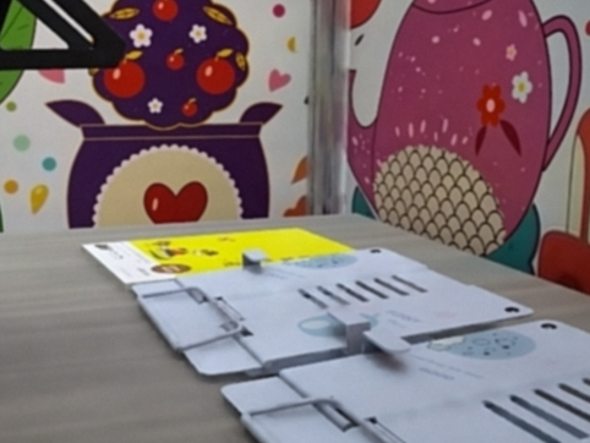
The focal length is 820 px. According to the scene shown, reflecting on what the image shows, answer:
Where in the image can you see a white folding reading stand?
(272, 296)

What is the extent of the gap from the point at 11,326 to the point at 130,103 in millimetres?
485

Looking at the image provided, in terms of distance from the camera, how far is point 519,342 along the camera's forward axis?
500 mm

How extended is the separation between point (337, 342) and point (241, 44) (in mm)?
614

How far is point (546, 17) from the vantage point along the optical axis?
70.6 centimetres

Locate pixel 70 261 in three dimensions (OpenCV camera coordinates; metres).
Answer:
(-0.211, 0.037, 0.750)

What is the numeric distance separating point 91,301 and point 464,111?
41.7 cm

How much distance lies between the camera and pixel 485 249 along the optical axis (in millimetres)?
804

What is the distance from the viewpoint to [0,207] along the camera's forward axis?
3.110 ft

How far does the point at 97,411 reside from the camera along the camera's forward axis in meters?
0.422

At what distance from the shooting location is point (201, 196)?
1.045m

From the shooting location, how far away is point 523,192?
2.453 feet

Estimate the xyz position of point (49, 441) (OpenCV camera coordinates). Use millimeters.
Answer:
(-118, 105, 386)

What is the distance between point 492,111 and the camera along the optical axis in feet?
2.562
